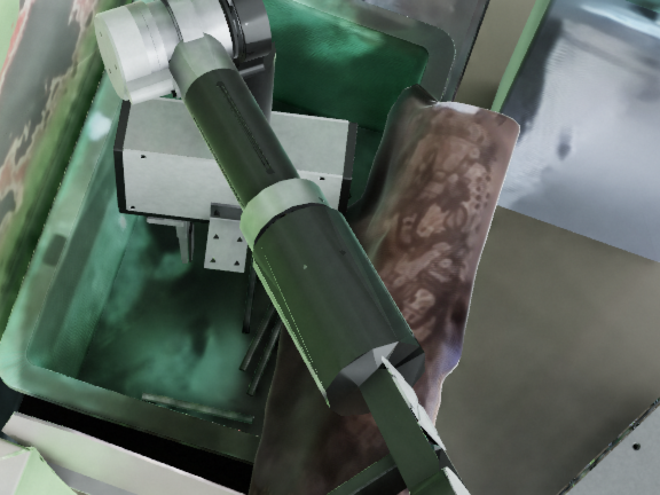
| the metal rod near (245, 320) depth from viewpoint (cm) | 133 |
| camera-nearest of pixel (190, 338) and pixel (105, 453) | pixel (105, 453) |
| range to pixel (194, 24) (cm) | 94 |
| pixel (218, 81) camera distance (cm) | 92 |
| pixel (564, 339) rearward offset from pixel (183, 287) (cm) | 98 |
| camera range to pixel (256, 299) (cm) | 134 |
